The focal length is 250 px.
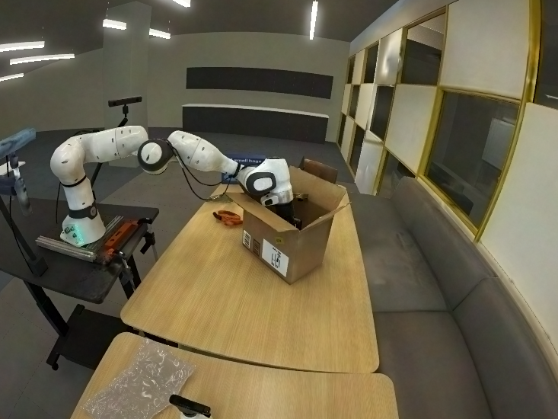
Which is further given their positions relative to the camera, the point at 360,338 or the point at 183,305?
the point at 183,305

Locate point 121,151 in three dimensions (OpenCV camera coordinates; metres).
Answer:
(-0.528, -0.195, 0.719)

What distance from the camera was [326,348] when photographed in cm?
72.3

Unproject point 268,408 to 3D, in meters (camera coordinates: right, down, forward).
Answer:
(-0.031, 0.534, 0.532)

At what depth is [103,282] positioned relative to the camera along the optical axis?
2.258 feet

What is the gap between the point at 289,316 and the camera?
2.735 feet

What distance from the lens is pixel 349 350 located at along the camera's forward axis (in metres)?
0.718

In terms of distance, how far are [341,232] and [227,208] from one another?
662mm

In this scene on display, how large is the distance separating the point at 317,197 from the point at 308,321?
0.496 m

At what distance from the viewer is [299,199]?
103.7 cm

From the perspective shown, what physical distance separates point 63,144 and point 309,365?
1.056 meters

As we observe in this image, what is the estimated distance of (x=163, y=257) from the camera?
3.352 ft

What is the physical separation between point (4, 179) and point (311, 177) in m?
1.124

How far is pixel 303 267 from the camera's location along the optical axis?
98.3cm

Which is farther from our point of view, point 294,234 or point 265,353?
point 294,234

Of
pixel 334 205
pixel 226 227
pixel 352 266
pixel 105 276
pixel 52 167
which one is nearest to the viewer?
pixel 52 167

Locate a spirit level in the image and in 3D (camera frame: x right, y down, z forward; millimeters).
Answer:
(117, 238), at (-638, 112, 855)

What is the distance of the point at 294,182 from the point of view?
1.130 metres
